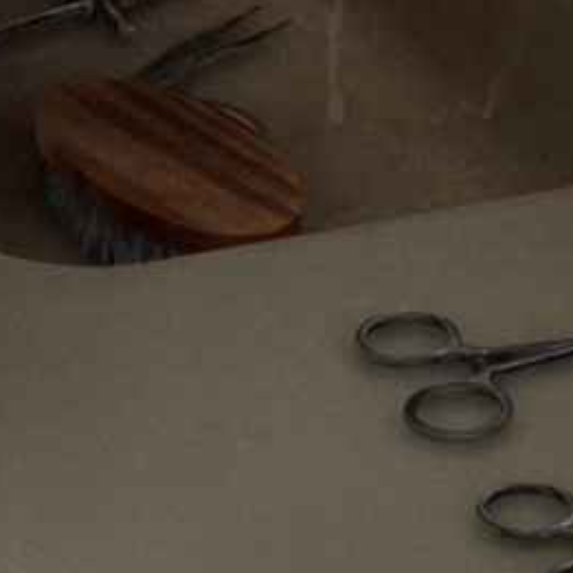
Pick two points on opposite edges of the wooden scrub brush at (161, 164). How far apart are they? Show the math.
Physical size ≈ 9.7 cm
Edge pixels: (39, 180), (276, 150)
Apparent size = √((276 − 39)² + (180 − 150)²) = 239 px
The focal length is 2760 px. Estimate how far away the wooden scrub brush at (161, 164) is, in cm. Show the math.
Distance from the camera = focal length × physical size / apparent size = 2760 × 9.7 / 239 = 112.0 cm
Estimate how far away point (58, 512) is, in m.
0.765
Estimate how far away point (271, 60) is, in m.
1.188
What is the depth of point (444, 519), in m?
0.765
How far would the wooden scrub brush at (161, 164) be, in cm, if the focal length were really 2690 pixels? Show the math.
Distance from the camera = focal length × physical size / apparent size = 2690 × 9.7 / 239 = 109.2 cm
